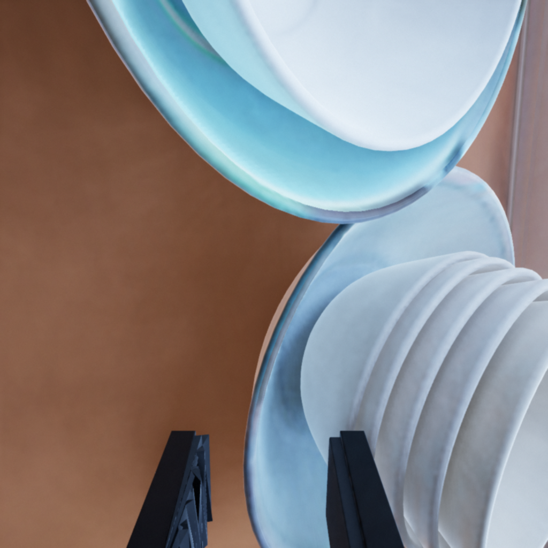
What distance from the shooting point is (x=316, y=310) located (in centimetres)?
19.2

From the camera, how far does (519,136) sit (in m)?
0.293

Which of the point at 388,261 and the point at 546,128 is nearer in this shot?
the point at 388,261

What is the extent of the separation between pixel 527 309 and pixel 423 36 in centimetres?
9.2

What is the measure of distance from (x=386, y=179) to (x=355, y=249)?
0.197 ft

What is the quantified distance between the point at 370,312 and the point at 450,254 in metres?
0.037

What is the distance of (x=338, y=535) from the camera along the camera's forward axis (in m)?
0.101

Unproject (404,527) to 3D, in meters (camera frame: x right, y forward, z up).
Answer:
(0.039, 0.133, -0.076)

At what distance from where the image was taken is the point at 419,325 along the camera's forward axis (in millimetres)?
131

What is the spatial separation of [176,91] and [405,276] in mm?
95

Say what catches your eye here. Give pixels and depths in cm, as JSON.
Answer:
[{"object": "small white bowl", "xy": [340, 366], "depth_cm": 14.5}]

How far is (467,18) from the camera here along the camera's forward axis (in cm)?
13.7

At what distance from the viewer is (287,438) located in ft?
0.618

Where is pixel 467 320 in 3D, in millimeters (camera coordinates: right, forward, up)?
(58, 132, -14)

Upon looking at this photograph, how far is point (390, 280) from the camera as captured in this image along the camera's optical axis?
0.155 m

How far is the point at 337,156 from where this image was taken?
0.136m

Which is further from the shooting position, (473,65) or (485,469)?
(473,65)
